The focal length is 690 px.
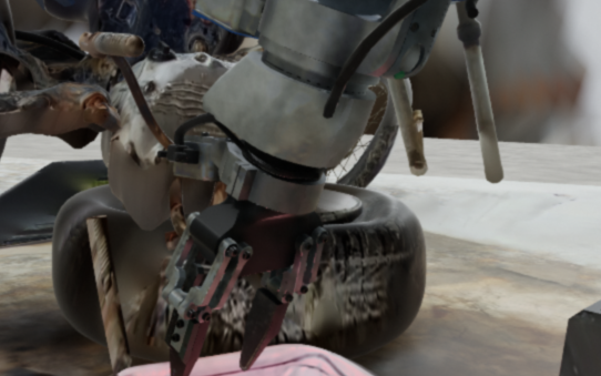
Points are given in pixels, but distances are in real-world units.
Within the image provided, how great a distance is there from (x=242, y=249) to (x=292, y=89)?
3.78 inches

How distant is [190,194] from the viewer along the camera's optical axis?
80.8cm

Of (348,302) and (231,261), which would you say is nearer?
(231,261)

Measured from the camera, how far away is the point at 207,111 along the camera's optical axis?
408mm

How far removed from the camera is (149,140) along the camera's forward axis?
75.5 centimetres

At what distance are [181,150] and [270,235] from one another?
0.077 meters

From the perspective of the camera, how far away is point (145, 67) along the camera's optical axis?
77.2cm

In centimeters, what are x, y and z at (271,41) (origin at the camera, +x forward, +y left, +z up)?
(36.2, 1.5, 7.6)

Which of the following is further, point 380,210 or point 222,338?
point 380,210

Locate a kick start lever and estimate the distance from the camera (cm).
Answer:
[126,47], 58.2 cm

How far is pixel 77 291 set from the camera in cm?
90.4

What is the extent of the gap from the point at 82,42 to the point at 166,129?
0.512ft

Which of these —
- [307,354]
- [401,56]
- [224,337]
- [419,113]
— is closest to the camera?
[401,56]

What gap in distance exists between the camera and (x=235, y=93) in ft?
1.248

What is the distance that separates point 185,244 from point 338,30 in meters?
0.151

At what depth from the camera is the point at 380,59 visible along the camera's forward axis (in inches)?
13.30

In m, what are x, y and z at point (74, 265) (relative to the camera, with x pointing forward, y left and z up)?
(0.904, 0.295, -0.101)

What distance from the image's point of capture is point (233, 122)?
0.388 m
